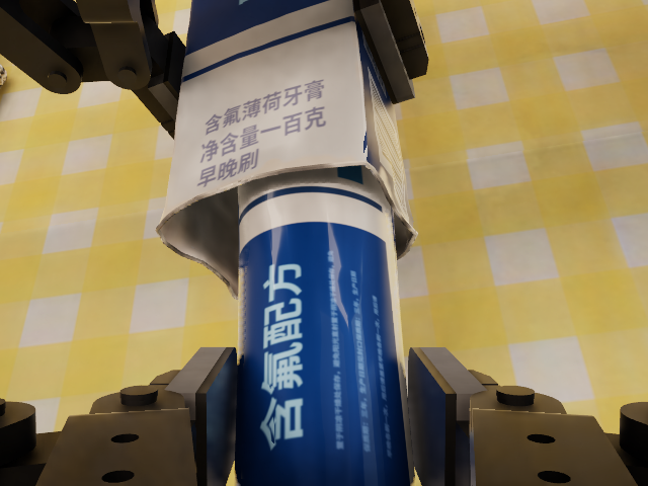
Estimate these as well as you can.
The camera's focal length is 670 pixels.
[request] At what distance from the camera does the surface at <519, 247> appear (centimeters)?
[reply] 29.9 cm.
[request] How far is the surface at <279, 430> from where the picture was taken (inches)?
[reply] 4.6 in.
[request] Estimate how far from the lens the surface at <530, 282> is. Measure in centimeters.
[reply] 28.8 cm.
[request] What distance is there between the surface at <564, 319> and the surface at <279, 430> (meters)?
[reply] 0.192 m.
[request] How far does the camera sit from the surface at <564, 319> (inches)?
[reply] 10.9 in.
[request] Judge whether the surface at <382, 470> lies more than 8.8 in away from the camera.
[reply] No.
